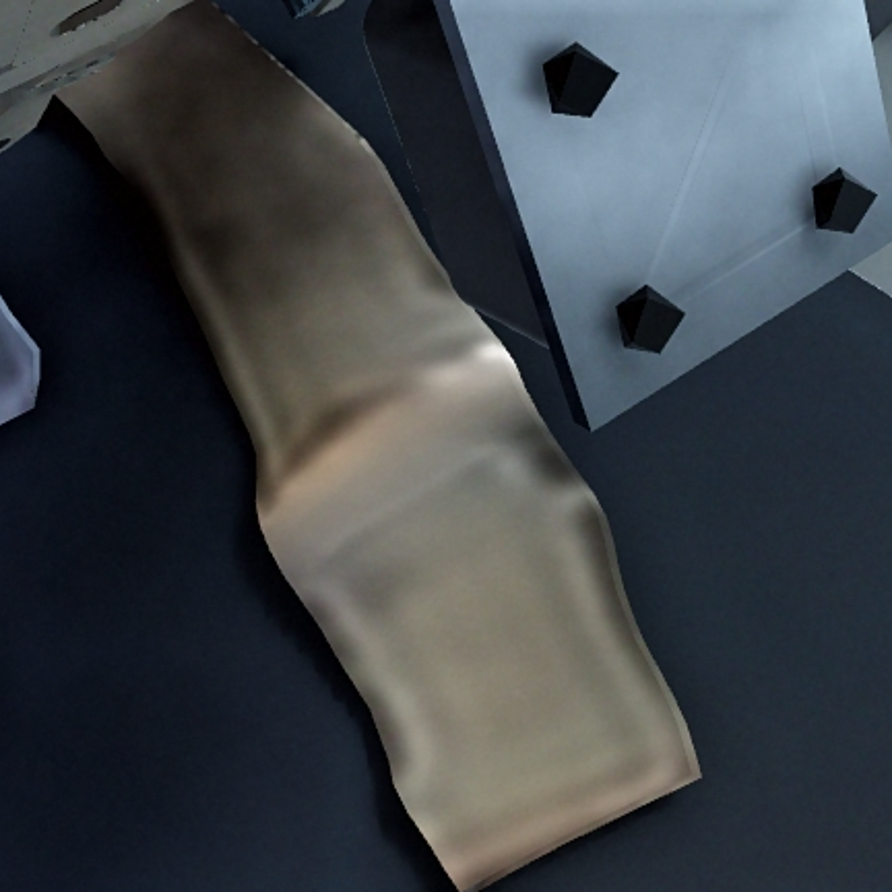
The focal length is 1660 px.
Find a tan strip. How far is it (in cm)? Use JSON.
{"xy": [473, 725], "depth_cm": 17.1}
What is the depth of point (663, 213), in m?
0.101
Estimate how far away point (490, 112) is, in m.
0.092
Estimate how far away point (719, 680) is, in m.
0.177
